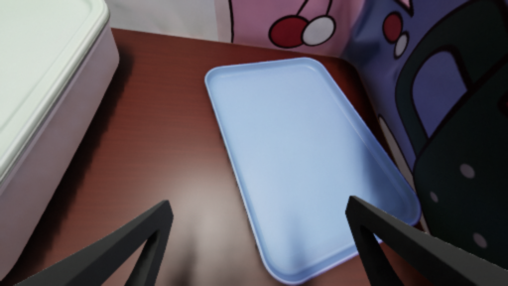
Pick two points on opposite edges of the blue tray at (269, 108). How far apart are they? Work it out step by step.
Actual size ~ 31.4 cm
Opposite edges: (253, 62), (354, 257)
Size in the image = sqrt((354 - 253)**2 + (257 - 62)**2) = 220 px
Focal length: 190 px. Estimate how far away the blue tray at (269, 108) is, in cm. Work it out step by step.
Depth = focal length * actual size / size in the image = 190 * 31.4 / 220 = 27.1 cm
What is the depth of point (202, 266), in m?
0.191
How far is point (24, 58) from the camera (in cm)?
18.1
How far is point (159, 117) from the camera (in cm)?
26.5
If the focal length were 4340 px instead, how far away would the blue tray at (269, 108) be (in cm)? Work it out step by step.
Depth = focal length * actual size / size in the image = 4340 * 31.4 / 220 = 619.4 cm
